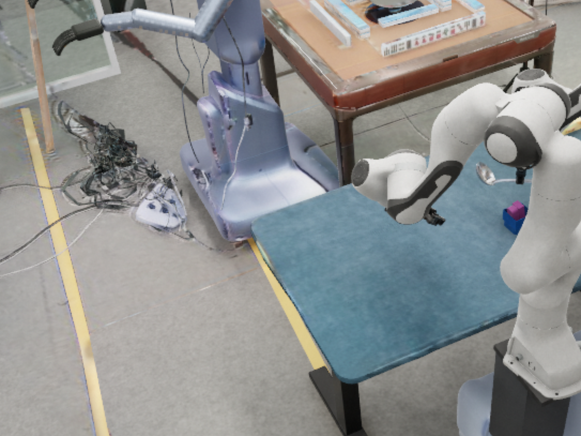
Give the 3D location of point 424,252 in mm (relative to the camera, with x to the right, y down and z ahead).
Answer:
(389, 100, 2363)

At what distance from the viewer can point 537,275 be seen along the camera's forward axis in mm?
1740

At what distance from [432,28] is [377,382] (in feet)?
4.622

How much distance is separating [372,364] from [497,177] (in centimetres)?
84.8

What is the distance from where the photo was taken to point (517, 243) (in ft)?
5.807

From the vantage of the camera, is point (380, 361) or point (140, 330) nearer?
point (380, 361)

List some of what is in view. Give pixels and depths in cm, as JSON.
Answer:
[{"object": "socket block", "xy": [159, 208], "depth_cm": 384.9}, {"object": "mahjong tiles", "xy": [442, 2], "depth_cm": 342.1}]

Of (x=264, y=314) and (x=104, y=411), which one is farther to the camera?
(x=264, y=314)

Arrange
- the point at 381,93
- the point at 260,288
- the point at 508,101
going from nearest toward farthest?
the point at 508,101
the point at 381,93
the point at 260,288

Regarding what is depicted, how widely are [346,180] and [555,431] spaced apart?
144.0 centimetres

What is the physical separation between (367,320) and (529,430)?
1.658 feet

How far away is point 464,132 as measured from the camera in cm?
172.3

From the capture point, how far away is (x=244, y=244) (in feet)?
11.905

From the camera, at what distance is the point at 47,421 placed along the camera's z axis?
2994 millimetres

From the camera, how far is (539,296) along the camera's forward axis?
6.107ft

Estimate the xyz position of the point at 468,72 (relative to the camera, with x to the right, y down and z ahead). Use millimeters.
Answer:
(699, -572, 3227)

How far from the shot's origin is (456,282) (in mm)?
2257

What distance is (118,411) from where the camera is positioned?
2.993 m
